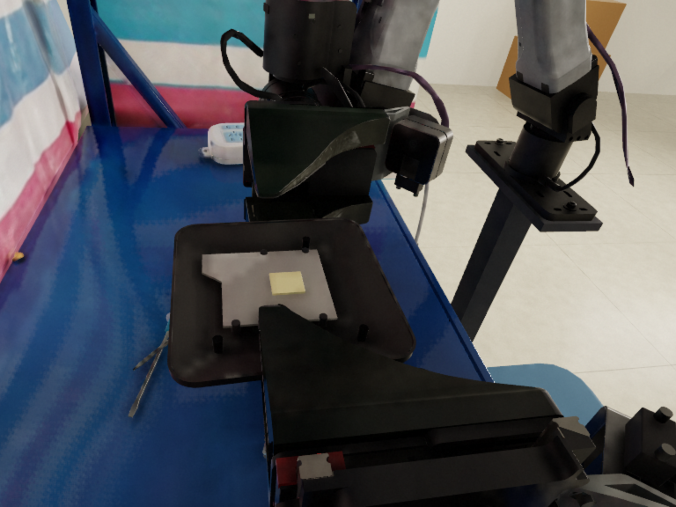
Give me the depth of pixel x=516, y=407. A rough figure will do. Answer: About 16 centimeters.
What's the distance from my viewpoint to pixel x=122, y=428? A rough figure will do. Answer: Around 29 centimeters.
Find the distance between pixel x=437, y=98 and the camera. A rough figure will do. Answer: Close to 39 centimeters.
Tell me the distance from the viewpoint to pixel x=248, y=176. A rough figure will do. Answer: It's about 33 centimeters away.
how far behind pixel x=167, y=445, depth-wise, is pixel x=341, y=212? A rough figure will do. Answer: Approximately 6 centimeters.
